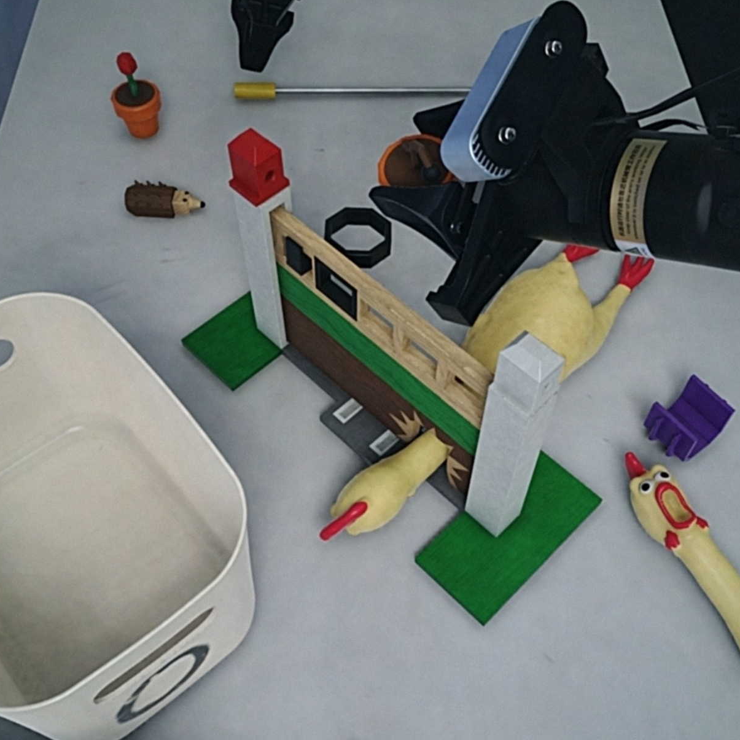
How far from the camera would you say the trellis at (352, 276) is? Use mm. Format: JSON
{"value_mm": 578}
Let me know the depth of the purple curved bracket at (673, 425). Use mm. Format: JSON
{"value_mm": 645}
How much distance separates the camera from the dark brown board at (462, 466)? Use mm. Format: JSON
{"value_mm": 622}
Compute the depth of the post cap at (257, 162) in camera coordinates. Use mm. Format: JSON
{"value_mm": 564}
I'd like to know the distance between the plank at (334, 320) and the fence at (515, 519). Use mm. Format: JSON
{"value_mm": 192}
